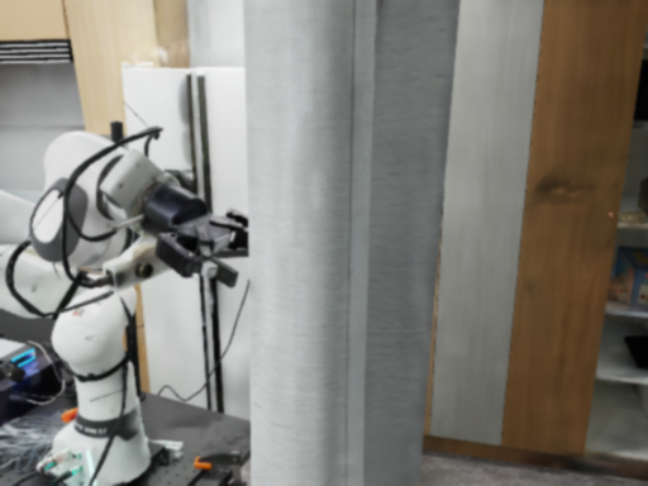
The tall wooden panel seen at (557, 244) — depth? I need it in cm. Roughly is fine. about 223 centimetres
Distance of pixel (432, 168) from the lens? I need it in cm. Roughly is fine. about 91 centimetres
Which has more distance from the camera: pixel (570, 72) or pixel (419, 327)? pixel (570, 72)
please estimate depth for pixel (341, 94)
I need it in cm. Roughly is fine. about 59 centimetres
distance from camera to pixel (162, 211)? I need it in cm. Roughly is fine. about 72 centimetres
I want to know how far pixel (432, 168) is from the tall wooden panel seen at (557, 244). I need it in cm. Roughly is fine. about 151 centimetres
Distance from pixel (419, 327) to pixel (341, 94)? I need it in cm. Roughly is fine. about 52 centimetres
